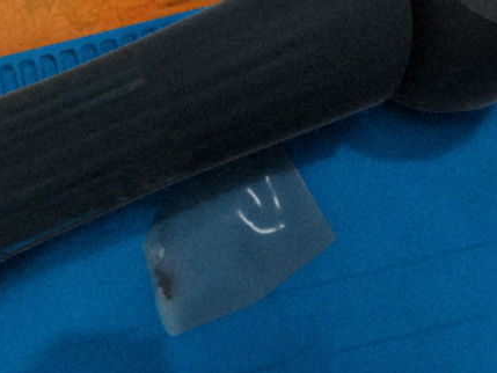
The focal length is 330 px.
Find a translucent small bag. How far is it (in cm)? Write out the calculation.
Location: (246, 234)
Endpoints: (149, 284), (309, 192)
Size in pixels = sqrt((309 - 149)**2 + (284 - 192)**2) = 185 px
Actual size ~ 5.2 cm
Depth = focal length * actual size / size in pixels = 330 * 5.2 / 185 = 9.3 cm
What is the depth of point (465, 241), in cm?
9.3
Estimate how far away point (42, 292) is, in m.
0.094
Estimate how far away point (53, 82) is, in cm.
6.4
